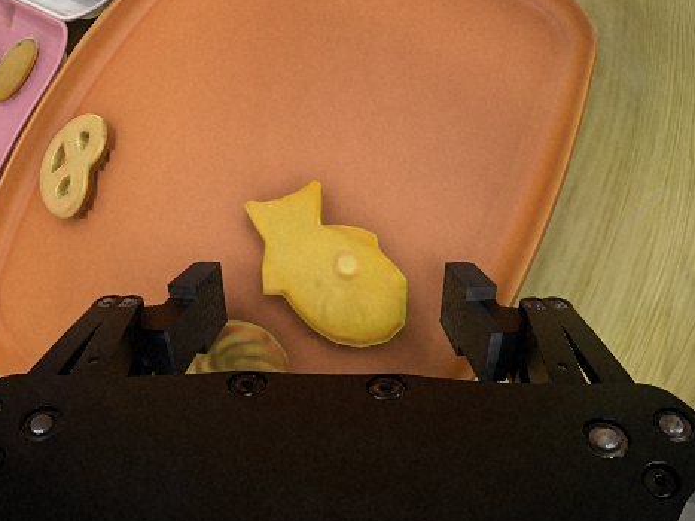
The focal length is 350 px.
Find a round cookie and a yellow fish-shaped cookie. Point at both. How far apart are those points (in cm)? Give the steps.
Round cookie: at (26, 57), depth ≈ 12.5 cm
Yellow fish-shaped cookie: at (368, 283), depth ≈ 10.6 cm
Offset across the image ≈ 22.1 cm
Depth offset = 12.5 - 10.6 = 1.9 cm
Straight-line distance = sqrt(offset across the image^2 + depth offset^2) = sqrt(22.1^2 + 1.9^2) = 22.2 cm
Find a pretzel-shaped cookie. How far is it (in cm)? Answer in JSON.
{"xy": [84, 151], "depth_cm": 11.7}
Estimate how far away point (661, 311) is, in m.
0.120
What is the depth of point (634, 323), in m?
0.120
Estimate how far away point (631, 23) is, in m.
0.141
